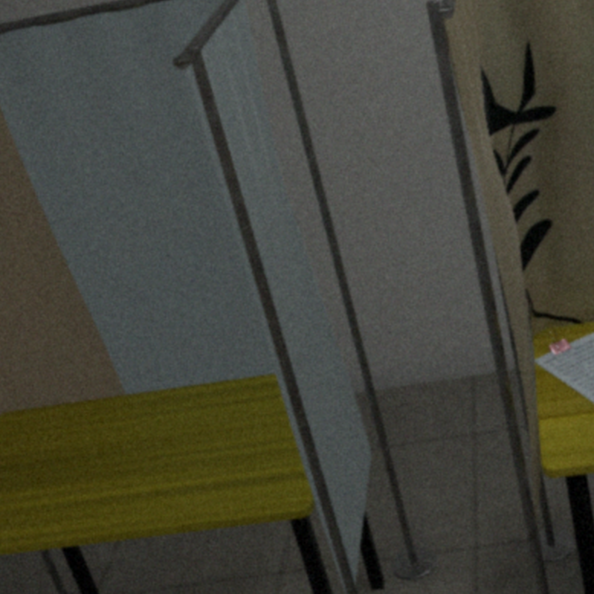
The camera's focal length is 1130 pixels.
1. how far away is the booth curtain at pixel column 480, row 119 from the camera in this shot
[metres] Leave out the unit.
2.17
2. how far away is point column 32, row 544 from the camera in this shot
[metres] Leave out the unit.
2.60
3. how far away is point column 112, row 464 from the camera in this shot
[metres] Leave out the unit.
2.82
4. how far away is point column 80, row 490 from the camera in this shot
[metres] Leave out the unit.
2.75
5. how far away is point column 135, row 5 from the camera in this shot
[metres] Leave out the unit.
2.61
